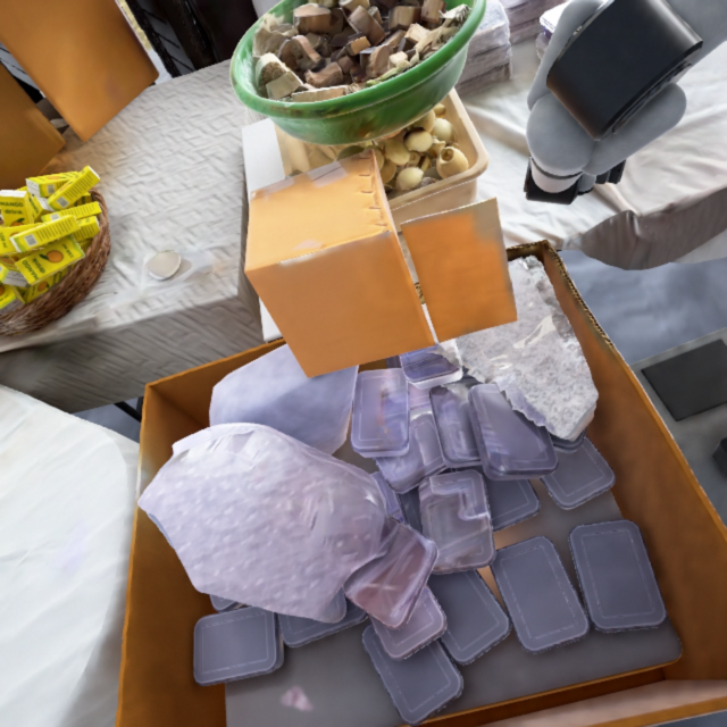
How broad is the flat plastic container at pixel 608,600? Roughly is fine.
4 in.
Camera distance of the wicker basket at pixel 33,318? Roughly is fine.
45 in.
